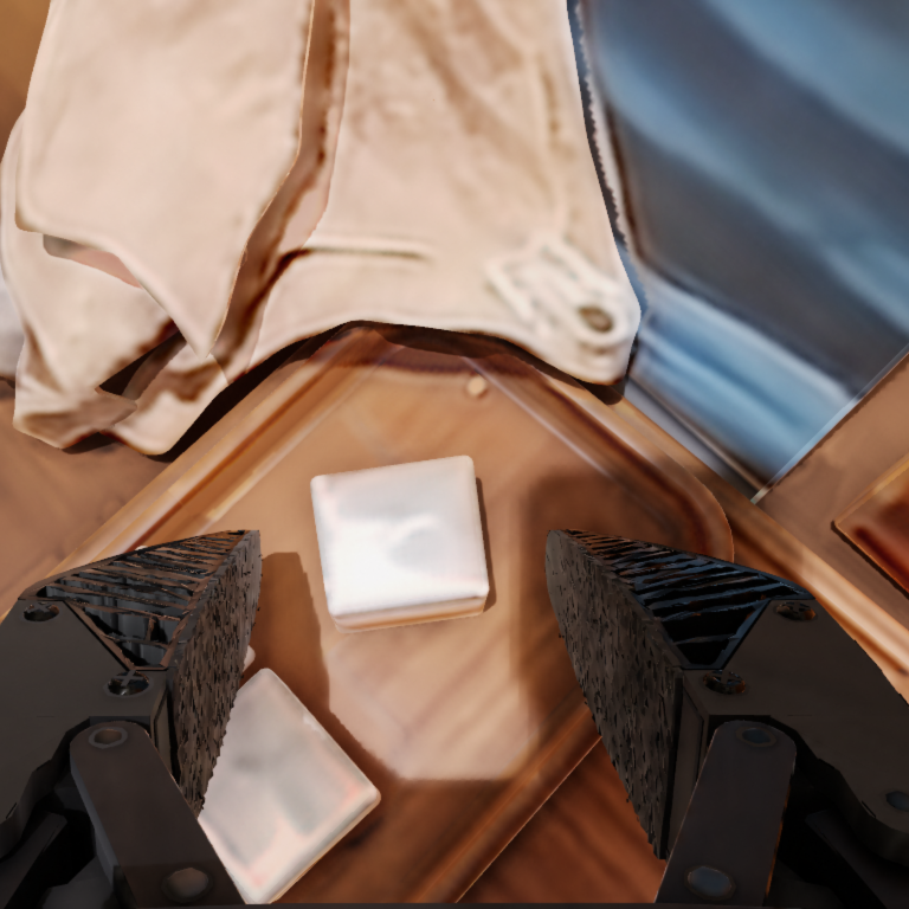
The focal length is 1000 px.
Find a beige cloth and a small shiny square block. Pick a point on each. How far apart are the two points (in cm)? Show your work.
Beige cloth: pixel (179, 204), depth ≈ 19.4 cm
Small shiny square block: pixel (378, 555), depth ≈ 18.9 cm
Difference in the image plane ≈ 7.8 cm
Depth difference = 19.4 - 18.9 = 0.5 cm
Straight-line distance = sqrt(difference in the image plane^2 + depth difference^2) = sqrt(7.8^2 + 0.5^2) = 7.8 cm
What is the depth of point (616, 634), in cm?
14.4
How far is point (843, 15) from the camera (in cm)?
15.1
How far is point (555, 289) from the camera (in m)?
0.202
